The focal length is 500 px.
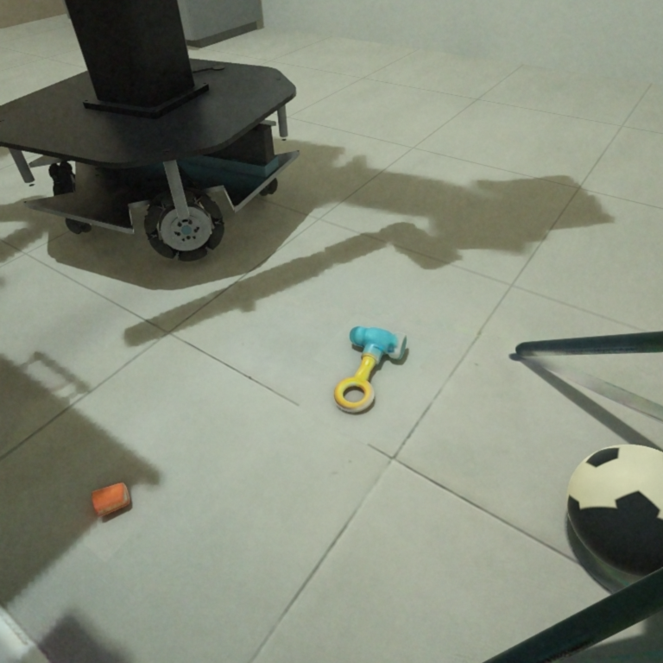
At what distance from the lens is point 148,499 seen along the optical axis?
0.65 m

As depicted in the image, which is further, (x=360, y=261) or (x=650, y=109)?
(x=650, y=109)

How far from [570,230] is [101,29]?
0.98 m

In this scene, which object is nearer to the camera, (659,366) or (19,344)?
(659,366)

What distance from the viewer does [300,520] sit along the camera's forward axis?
2.032 ft

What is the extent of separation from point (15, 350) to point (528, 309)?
894mm

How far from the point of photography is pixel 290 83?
1034mm

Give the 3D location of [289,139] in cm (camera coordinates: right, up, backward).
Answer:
(-12.3, 56.3, -146.8)

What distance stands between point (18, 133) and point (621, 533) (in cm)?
107.0

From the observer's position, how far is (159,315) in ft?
2.98

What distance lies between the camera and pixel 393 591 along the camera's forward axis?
0.56 meters

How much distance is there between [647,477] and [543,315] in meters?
0.42

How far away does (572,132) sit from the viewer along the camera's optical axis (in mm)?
1447

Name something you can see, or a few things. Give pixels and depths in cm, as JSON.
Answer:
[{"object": "orange cylinder", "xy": [115, 495], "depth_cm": 62.1}]

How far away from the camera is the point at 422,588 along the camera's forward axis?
21.98 inches

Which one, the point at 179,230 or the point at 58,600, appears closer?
the point at 58,600

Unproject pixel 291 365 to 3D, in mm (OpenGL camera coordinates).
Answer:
(-65, -55, -810)

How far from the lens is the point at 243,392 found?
772 mm
